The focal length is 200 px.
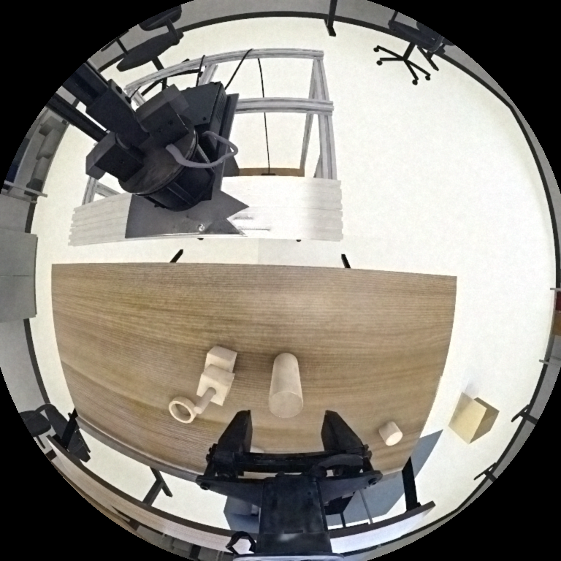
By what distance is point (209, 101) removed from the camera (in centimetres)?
17.6

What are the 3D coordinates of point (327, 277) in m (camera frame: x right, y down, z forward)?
(0.055, -0.004, 0.234)

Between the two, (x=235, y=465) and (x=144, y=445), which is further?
(x=144, y=445)

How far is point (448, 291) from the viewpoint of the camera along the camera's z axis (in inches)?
9.04

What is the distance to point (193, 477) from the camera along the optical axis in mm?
236

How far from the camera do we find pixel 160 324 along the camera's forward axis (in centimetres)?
23.9

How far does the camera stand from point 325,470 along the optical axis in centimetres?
7.0

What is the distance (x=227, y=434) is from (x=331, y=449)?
66 mm

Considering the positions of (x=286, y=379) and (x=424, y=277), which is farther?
(x=424, y=277)

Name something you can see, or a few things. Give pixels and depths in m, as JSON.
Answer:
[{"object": "light wooden ring", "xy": [177, 400], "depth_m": 0.227}, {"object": "tall light wooden cylinder", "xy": [286, 406], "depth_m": 0.146}, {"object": "light wooden cube", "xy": [221, 359], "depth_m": 0.207}, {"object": "short light wooden cylinder", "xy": [389, 433], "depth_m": 0.208}]

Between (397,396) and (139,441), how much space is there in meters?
0.49

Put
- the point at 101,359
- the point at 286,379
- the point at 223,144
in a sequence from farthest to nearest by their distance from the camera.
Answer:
the point at 101,359 > the point at 223,144 > the point at 286,379

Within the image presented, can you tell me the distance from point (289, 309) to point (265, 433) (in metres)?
0.19

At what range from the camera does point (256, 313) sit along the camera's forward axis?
0.24 m

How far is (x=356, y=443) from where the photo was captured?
85mm

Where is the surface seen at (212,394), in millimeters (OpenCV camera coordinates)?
(-68, 113, 171)

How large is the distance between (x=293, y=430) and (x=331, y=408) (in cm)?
6.6

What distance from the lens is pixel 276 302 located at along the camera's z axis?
23.5 cm
